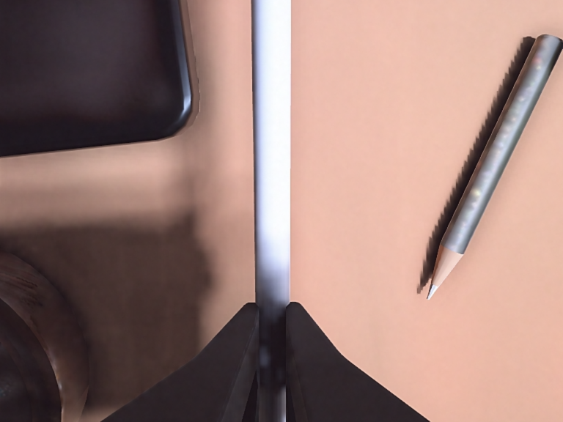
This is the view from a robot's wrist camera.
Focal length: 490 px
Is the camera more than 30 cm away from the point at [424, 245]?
no

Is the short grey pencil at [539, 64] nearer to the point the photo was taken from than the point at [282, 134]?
no

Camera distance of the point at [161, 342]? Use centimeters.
15.7

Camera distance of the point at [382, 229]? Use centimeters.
15.0

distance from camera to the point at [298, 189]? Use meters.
0.147

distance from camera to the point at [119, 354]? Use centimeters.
15.8

